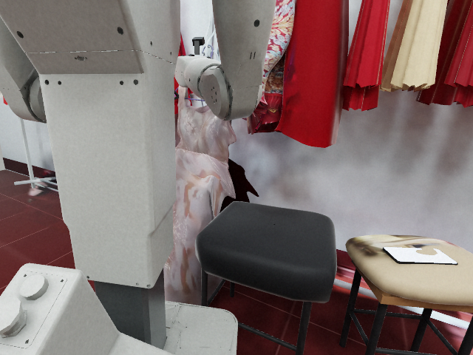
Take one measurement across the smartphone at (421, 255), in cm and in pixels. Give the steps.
Physical size ≈ 16.5 cm
Edges: (388, 255), (449, 256)
Apparent size = √((449 − 388)² + (256 − 255)²) = 61 px
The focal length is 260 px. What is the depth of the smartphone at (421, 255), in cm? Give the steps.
Distance from the camera = focal length × physical size / apparent size = 260 × 16.5 / 61 = 70.3 cm
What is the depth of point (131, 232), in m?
0.473
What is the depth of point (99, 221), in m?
0.479
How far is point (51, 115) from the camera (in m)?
0.433
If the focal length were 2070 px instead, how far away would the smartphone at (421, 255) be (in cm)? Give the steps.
Distance from the camera = focal length × physical size / apparent size = 2070 × 16.5 / 61 = 559.9 cm
